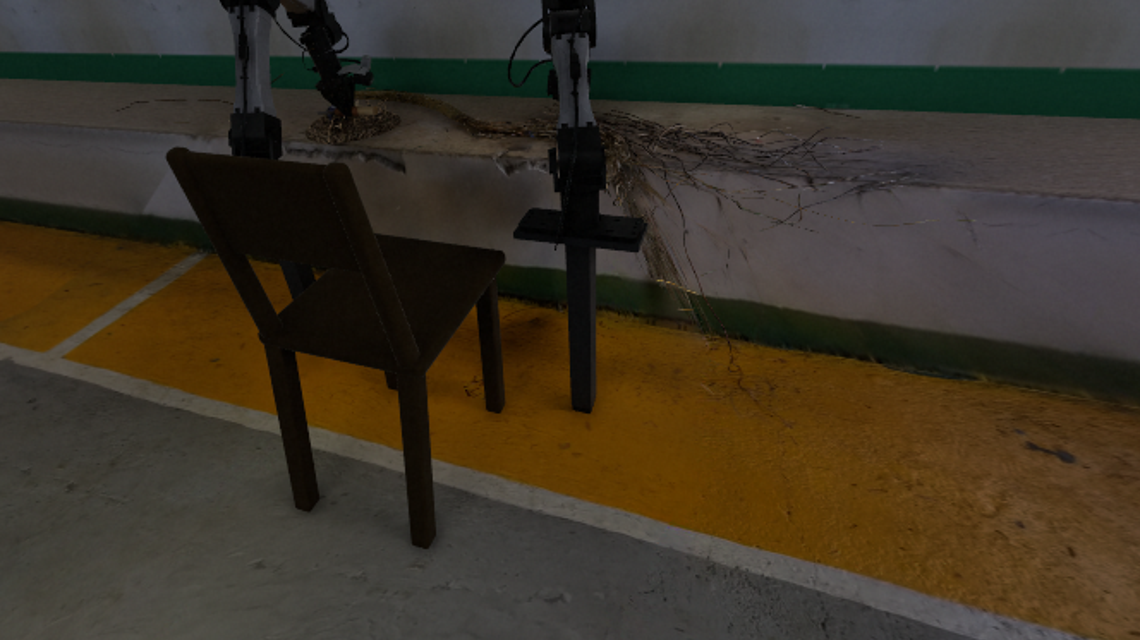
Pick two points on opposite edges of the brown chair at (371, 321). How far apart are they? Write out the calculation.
Actual size: about 38.6 cm
Edges: (268, 360), (496, 275)
Size in pixels = sqrt((496 - 268)^2 + (360 - 275)^2) = 243 px
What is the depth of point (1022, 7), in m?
1.19
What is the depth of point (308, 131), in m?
1.51
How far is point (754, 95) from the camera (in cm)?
145.4
